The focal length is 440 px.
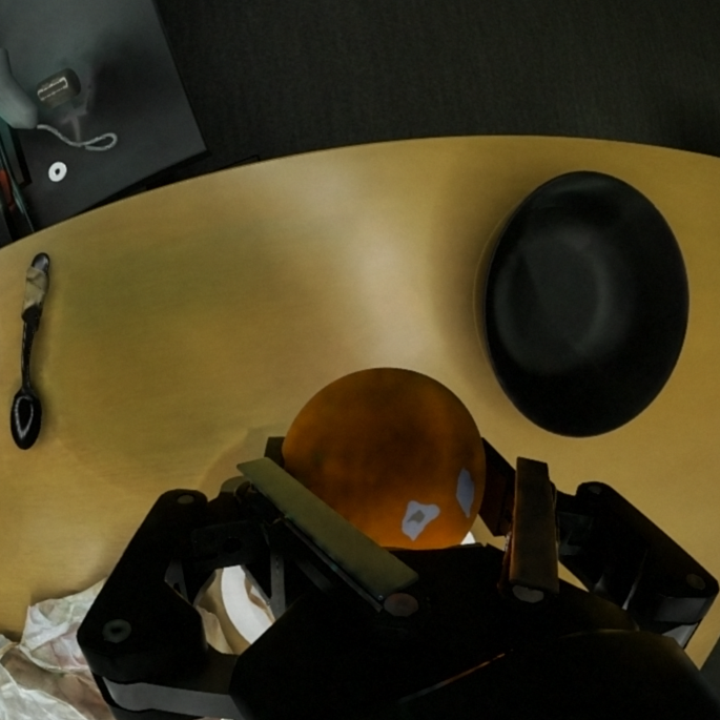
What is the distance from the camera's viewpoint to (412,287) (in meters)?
0.301

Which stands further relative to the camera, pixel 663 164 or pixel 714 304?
pixel 714 304

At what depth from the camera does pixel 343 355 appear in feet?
1.004

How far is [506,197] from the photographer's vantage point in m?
0.295

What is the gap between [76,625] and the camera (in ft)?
1.031

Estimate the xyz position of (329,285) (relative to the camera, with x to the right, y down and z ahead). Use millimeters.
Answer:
(-20, -50, 293)

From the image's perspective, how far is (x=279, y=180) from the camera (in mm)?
272

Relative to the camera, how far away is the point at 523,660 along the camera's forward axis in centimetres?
3.6

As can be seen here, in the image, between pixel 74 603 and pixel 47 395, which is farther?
pixel 74 603

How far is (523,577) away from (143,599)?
7.1cm

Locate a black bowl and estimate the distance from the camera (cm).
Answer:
[593,312], 31.6 cm

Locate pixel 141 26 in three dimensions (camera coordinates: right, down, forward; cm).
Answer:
(-18.4, -31.9, 29.4)

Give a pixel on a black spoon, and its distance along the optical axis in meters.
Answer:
[29,427], 0.277 meters

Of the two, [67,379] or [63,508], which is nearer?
[67,379]

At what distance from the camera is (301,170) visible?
0.273 meters

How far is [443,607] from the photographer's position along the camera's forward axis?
0.075 meters

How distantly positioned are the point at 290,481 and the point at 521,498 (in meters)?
0.056

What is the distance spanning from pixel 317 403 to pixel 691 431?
0.439 metres

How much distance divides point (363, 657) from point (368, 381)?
86mm
